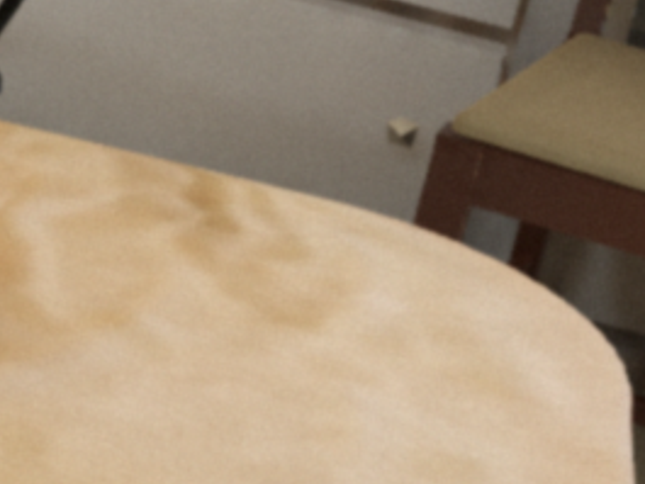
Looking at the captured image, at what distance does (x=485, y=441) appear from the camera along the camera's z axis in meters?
2.015

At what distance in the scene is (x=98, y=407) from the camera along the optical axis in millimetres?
1939

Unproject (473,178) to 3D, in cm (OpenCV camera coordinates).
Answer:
(13.7, -5.8, 354.7)

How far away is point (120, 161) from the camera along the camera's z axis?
2.278 meters

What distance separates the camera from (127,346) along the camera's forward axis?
2.015m

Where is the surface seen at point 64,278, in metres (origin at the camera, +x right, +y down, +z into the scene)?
(-0.139, 0.020, 2.088)

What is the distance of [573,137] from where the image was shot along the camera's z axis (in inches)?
139.47

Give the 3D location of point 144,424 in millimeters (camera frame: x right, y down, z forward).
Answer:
(-88, 91, 1932)

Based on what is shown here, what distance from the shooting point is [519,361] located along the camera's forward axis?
2.131 metres

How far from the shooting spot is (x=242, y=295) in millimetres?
2125

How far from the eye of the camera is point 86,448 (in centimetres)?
188.9

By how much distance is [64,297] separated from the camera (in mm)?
2062

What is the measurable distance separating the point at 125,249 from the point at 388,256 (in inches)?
6.71
